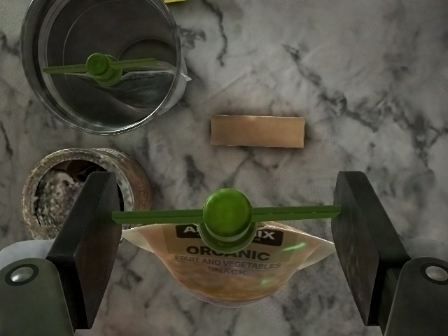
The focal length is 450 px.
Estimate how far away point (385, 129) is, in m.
0.368
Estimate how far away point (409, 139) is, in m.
0.367
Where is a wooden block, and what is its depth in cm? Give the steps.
Pixel: (253, 128)
Endpoints: (210, 129), (304, 132)
Span in pixels = √((304 - 210)² + (132 - 129)²) = 94 px
True span ≈ 7.6 cm
Depth = focal length · true span / span in pixels = 450 · 7.6 / 94 = 36.4 cm
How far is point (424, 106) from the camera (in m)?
0.364
